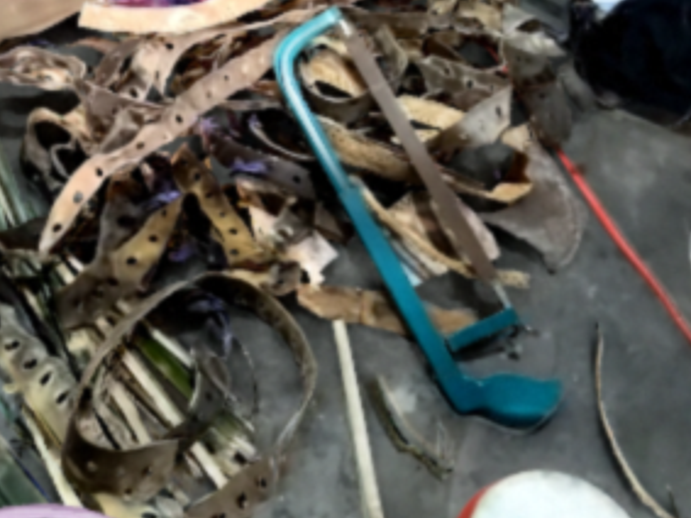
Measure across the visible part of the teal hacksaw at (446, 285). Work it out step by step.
Physical span ≈ 46.2 cm
Endpoints: (304, 24), (524, 429)
Span in pixels = √((524 - 304)² + (429 - 24)²) = 461 px
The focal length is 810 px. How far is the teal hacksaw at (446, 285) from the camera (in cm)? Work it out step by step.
Distance = focal length · physical span / span in pixels = 810 · 46.2 / 461 = 81.2 cm
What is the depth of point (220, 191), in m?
0.800
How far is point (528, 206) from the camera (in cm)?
94.8
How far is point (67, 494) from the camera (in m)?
0.626
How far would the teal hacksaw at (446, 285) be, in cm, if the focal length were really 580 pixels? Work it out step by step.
Distance = focal length · physical span / span in pixels = 580 · 46.2 / 461 = 58.1 cm
